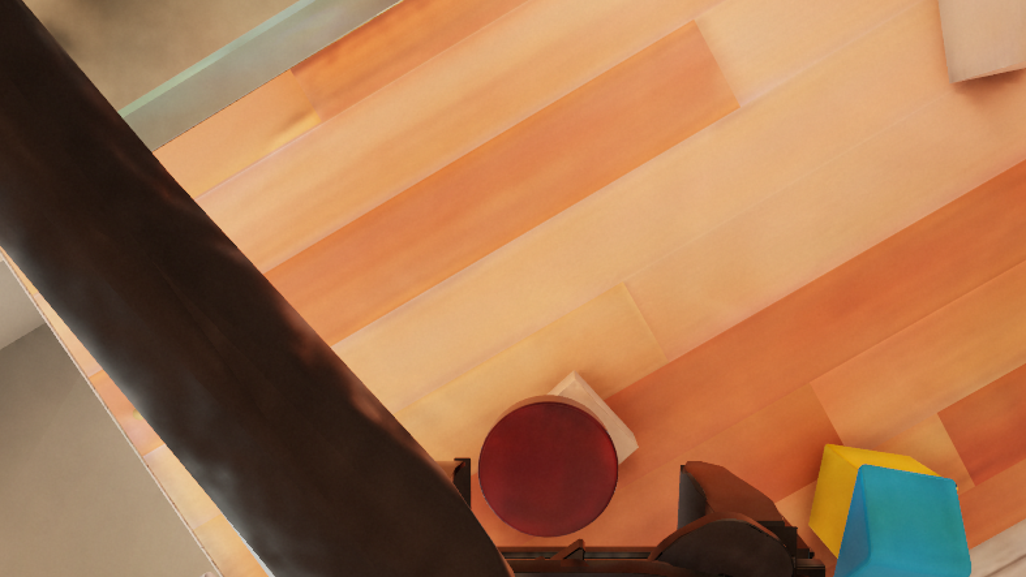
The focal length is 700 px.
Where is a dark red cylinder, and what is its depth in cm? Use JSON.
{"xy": [553, 479], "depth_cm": 20.0}
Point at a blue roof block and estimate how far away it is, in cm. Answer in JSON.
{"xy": [906, 547], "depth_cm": 19.0}
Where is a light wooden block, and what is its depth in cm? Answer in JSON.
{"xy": [983, 17], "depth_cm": 20.7}
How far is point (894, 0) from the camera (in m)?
0.217
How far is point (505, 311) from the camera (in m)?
0.226
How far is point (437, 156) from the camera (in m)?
0.220
